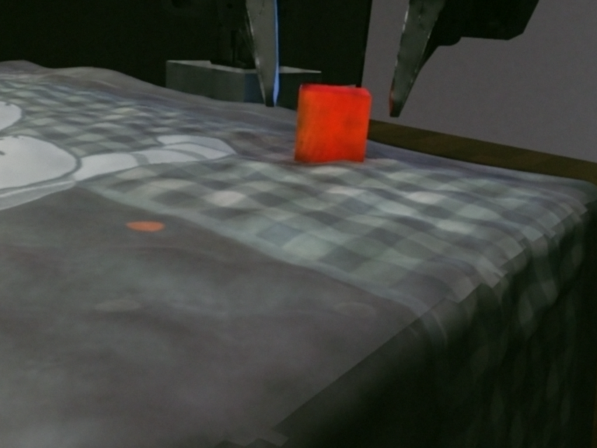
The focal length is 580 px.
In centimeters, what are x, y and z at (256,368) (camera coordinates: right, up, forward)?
(-0.7, -2.4, 9.6)

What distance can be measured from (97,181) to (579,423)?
22.1 centimetres

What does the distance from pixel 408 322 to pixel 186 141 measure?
16.2 centimetres

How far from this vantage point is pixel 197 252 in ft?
0.463

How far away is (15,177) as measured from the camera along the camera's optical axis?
7.67 inches

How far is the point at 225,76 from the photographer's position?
66.3 cm

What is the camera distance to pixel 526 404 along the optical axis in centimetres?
19.2

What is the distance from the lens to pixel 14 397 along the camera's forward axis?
0.081 meters

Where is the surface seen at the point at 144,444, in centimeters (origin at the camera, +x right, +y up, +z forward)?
(-2.0, -2.8, 7.4)

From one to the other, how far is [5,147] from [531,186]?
0.212m

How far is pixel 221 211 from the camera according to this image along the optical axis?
0.171m

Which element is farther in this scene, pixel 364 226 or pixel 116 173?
pixel 116 173

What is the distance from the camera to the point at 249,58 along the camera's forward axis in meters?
0.706

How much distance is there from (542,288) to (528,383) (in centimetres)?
3.3

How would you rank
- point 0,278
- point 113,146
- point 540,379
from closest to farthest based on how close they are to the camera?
point 0,278 → point 540,379 → point 113,146

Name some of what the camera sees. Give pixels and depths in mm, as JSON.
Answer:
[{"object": "small red block", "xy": [326, 129], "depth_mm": 244}]

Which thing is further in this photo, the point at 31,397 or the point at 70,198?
the point at 70,198

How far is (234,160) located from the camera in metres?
0.227
